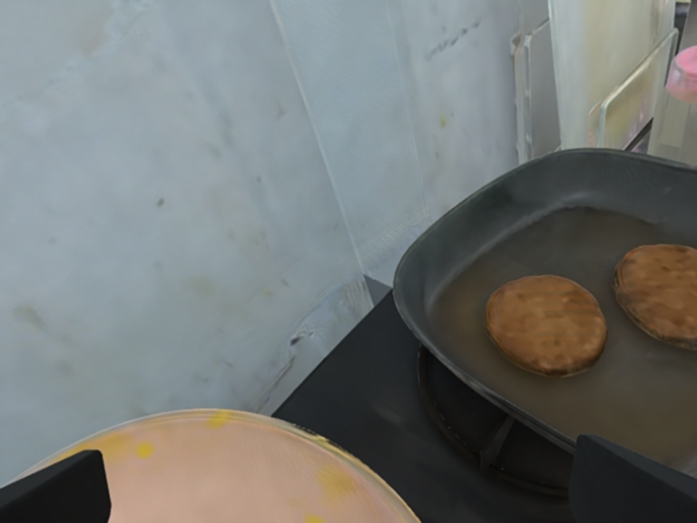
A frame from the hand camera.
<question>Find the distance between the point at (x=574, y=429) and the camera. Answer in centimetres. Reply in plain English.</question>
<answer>The point at (x=574, y=429) appears at a camera distance of 29.8 centimetres.</answer>
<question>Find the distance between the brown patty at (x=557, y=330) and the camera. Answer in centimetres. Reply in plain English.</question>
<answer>The brown patty at (x=557, y=330) appears at a camera distance of 33.4 centimetres.</answer>
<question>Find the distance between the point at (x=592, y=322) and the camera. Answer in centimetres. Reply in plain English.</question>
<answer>The point at (x=592, y=322) appears at a camera distance of 33.1 centimetres.</answer>
